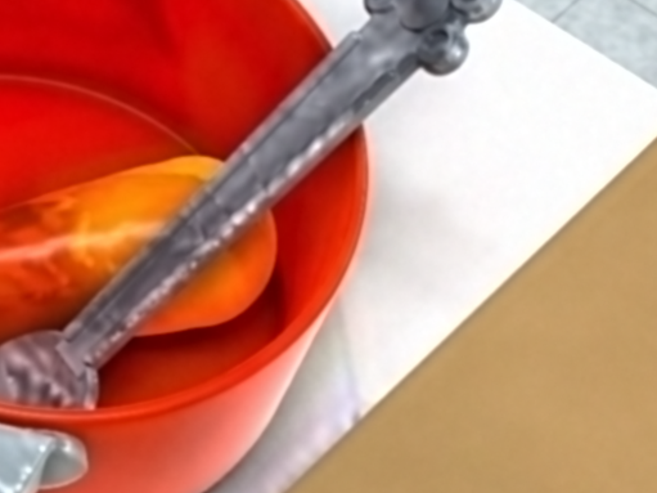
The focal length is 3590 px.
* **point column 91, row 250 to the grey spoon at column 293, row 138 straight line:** 3 centimeters
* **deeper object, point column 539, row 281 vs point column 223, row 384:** point column 223, row 384
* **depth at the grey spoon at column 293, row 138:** 48 centimeters
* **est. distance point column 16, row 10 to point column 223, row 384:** 8 centimeters
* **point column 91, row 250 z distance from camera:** 48 centimeters
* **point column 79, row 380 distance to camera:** 48 centimeters
